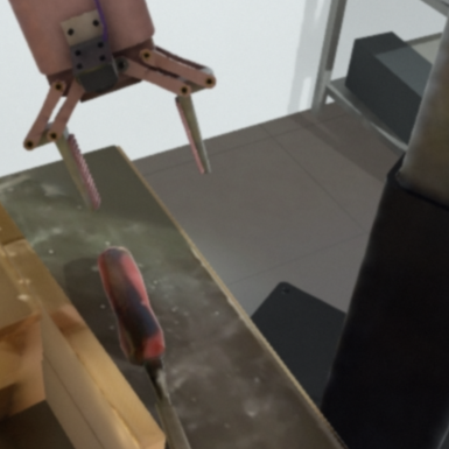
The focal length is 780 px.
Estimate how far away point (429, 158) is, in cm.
66.3
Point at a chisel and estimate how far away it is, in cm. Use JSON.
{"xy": [148, 332], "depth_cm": 60.9}
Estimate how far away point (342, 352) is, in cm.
85.2
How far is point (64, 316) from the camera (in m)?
0.50
